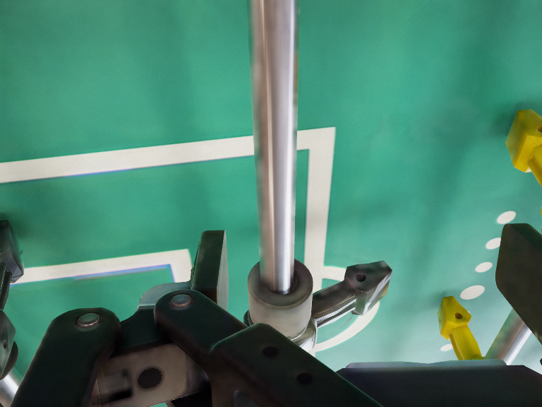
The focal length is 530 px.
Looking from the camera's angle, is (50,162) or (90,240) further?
(90,240)

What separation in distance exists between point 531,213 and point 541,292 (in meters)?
0.262

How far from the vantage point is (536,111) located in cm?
30.4

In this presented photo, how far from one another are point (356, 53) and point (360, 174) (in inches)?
3.30

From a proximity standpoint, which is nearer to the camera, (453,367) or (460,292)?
(453,367)

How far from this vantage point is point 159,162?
290mm

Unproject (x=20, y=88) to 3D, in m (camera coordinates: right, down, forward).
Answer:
(-0.116, -0.053, 0.246)

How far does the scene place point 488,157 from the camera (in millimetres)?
326

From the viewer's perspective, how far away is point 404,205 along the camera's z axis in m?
0.347

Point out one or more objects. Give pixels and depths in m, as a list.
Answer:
- foosball stick [274, 149]: 0.186 m

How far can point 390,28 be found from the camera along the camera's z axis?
0.252 meters

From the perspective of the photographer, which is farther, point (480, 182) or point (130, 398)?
point (480, 182)

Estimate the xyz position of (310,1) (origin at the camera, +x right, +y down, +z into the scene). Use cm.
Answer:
(1.7, -8.9, 23.6)

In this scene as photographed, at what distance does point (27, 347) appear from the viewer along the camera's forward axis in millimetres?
401

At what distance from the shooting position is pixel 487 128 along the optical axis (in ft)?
1.010

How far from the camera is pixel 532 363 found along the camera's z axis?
22.28 inches

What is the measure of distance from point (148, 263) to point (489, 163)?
22.6cm

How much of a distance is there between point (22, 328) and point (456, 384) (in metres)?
0.363
